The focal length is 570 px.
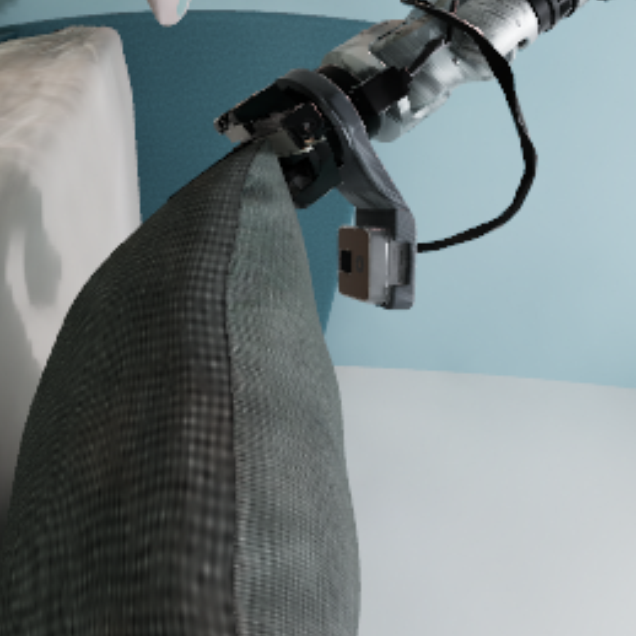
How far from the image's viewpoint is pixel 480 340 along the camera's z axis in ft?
5.815

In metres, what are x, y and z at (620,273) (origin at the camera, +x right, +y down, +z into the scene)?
(0.958, -0.193, 1.681)

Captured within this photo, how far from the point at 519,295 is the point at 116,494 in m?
1.706

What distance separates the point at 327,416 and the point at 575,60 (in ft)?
4.805

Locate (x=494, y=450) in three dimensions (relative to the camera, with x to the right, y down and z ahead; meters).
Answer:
(0.514, 0.348, 1.572)

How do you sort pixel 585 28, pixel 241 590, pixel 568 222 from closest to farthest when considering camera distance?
pixel 241 590, pixel 585 28, pixel 568 222

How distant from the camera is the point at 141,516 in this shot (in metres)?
0.115

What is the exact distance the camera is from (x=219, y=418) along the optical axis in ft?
0.479

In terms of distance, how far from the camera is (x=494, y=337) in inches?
69.83

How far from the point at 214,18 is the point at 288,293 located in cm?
104.6

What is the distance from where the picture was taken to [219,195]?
0.231 m

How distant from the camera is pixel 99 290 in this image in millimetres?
207

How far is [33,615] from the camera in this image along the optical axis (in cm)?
11.0

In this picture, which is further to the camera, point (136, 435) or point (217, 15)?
point (217, 15)

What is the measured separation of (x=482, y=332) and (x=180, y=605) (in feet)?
5.724

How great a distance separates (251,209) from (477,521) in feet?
4.306

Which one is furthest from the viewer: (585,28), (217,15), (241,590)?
(585,28)

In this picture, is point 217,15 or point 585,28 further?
point 585,28

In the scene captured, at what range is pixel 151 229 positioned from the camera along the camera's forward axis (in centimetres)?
22.3

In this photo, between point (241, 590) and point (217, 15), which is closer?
point (241, 590)

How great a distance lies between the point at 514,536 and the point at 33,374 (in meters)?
1.317

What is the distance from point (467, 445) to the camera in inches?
61.76

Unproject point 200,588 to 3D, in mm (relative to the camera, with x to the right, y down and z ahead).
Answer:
(-22, 52, 101)
